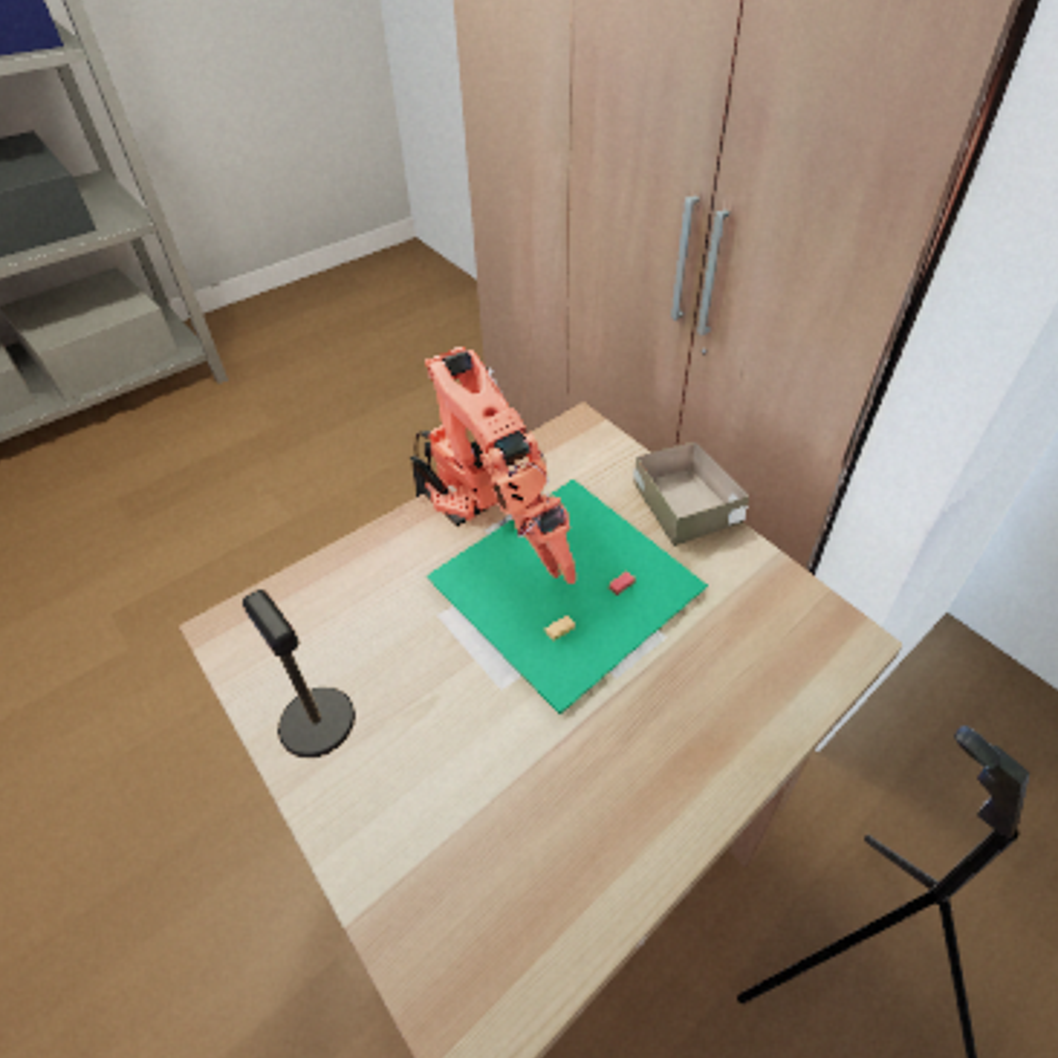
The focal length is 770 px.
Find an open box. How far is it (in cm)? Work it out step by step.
Location: (703, 498)
Edges: (665, 449), (717, 531)
Apparent size = √((717 − 665)² + (531 − 449)²) = 97 px
Actual size ≈ 14.0 cm
Distance from the camera = focal length × actual size ÷ apparent size = 770 × 14.0 ÷ 97 = 111.1 cm
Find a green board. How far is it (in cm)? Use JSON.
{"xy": [608, 634], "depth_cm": 92.2}
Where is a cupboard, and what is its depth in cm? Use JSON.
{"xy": [521, 198], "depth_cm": 144.9}
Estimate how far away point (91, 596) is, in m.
1.803
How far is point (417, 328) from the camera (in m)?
2.619
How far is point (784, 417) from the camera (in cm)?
119.7
